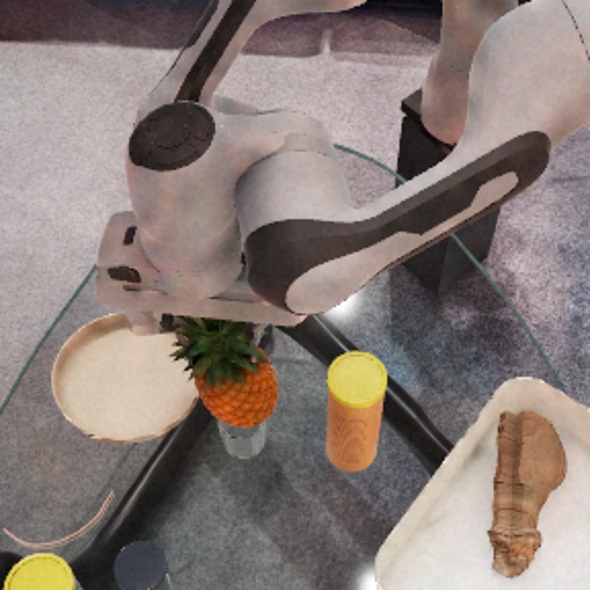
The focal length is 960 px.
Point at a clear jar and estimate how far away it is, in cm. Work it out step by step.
Position in the image: (132, 574)
Edges: (115, 565), (167, 565)
Size in the image = 167 - 115 = 52 px
Physical size: about 6.0 cm
Distance = focal length * physical size / size in the image = 960 * 6.0 / 52 = 110.8 cm
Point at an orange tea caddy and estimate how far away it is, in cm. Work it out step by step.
Position in the image: (365, 384)
Edges: (328, 411), (380, 413)
Size in the image = sqrt((380 - 328)^2 + (413 - 411)^2) = 52 px
Physical size: about 6.2 cm
Distance = focal length * physical size / size in the image = 960 * 6.2 / 52 = 114.5 cm
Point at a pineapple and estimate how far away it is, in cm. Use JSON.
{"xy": [240, 396], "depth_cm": 105.4}
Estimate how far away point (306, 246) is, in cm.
72.9
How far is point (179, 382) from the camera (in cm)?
130.0
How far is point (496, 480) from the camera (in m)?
1.18
